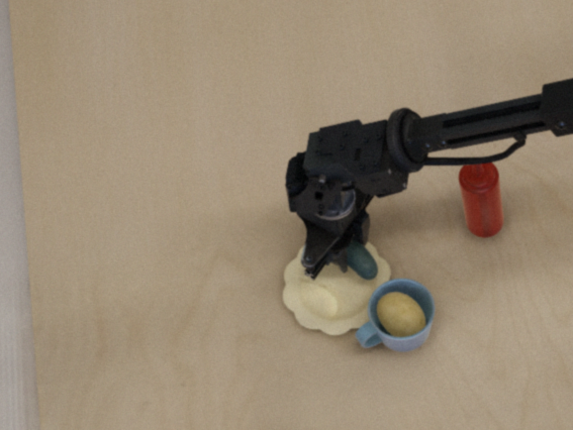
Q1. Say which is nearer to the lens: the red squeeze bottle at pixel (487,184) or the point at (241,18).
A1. red squeeze bottle at pixel (487,184)

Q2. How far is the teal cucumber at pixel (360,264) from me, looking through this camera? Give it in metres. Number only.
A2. 1.30

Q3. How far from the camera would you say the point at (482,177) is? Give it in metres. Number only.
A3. 1.26

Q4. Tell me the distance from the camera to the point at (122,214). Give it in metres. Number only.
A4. 1.39

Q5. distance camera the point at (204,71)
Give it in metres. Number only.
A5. 1.46

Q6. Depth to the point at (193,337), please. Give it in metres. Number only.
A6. 1.32

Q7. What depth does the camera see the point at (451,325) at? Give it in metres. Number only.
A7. 1.30

